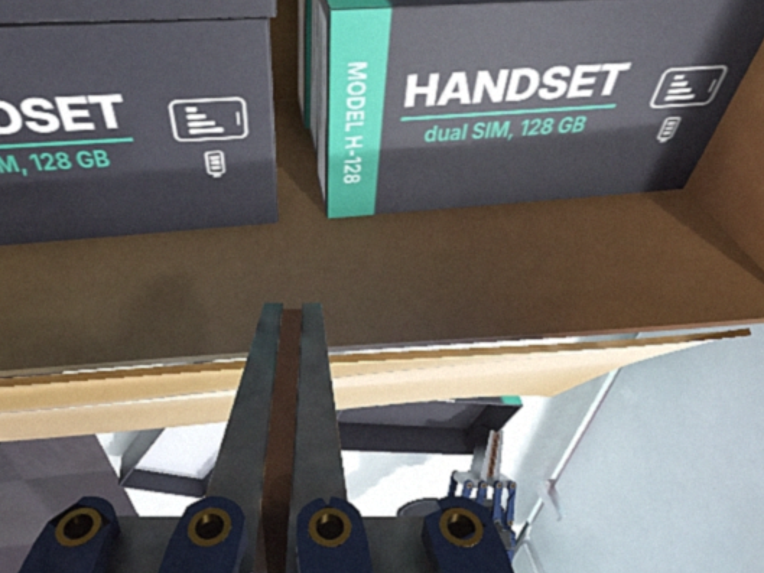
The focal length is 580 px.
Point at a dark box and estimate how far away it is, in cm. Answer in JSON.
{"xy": [587, 77], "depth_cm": 26.3}
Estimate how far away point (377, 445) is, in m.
0.653
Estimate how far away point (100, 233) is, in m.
0.286
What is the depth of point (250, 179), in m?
0.276
